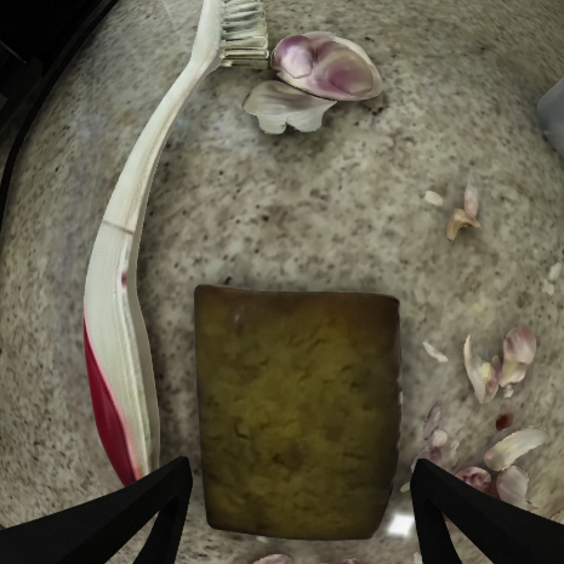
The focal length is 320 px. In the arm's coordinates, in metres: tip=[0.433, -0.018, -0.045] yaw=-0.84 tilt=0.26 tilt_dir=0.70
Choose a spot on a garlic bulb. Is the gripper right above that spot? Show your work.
Garlic bulb: at (342, 69)
Spot straight below the gripper: (301, 458)
Gap right in the picture ≈ 0.012 m
Gap up in the picture ≈ 0.157 m
Picture right, in the arm's axes = (cos(yaw), sin(yaw)) = (cos(-0.84), sin(-0.84)) = (0.667, -0.745)
Picture up, in the arm's axes = (-sin(yaw), cos(yaw)) = (0.745, 0.667)
Move = gap right × picture right + gap up × picture up = 0.012 × (0.667, -0.745) + 0.157 × (0.745, 0.667) = (0.125, 0.096) m
New position = tip + move = (0.433, -0.018) + (0.125, 0.096) = (0.558, 0.078) m
Distance to move = √(0.125² + 0.096²) = 0.158 m
Lined up (within 0.02 m)? 0.158 ≥ 0.02, so no
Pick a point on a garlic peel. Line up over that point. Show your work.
Garlic peel: at (513, 351)
Spot straight below the gripper: (301, 458)
Gap right in the picture ≈ 0.087 m
Gap up in the picture ≈ 0.044 m
Picture right, in the arm's axes = (cos(yaw), sin(yaw)) = (cos(-0.84), sin(-0.84)) = (0.667, -0.745)
Picture up, in the arm's axes = (-sin(yaw), cos(yaw)) = (0.745, 0.667)
Move = gap right × picture right + gap up × picture up = 0.087 × (0.667, -0.745) + 0.044 × (0.745, 0.667) = (0.091, -0.035) m
New position = tip + move = (0.433, -0.018) + (0.091, -0.035) = (0.524, -0.053) m
Distance to move = √(0.091² + (-0.035)²) = 0.097 m
Lined up to begin with (within 0.02 m)? 0.097 ≥ 0.02, so no
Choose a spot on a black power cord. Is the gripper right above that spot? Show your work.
Black power cord: at (90, 27)
Spot straight below the gripper: (301, 458)
Gap right in the picture ≈ -0.134 m
Gap up in the picture ≈ 0.229 m
Picture right, in the arm's axes = (cos(yaw), sin(yaw)) = (cos(-0.84), sin(-0.84)) = (0.667, -0.745)
Picture up, in the arm's axes = (-sin(yaw), cos(yaw)) = (0.745, 0.667)
Move = gap right × picture right + gap up × picture up = -0.134 × (0.667, -0.745) + 0.229 × (0.745, 0.667) = (0.081, 0.253) m
New position = tip + move = (0.433, -0.018) + (0.081, 0.253) = (0.514, 0.235) m
Distance to move = √(0.081² + 0.253²) = 0.266 m
Lined up (within 0.02 m)? 0.266 ≥ 0.02, so no
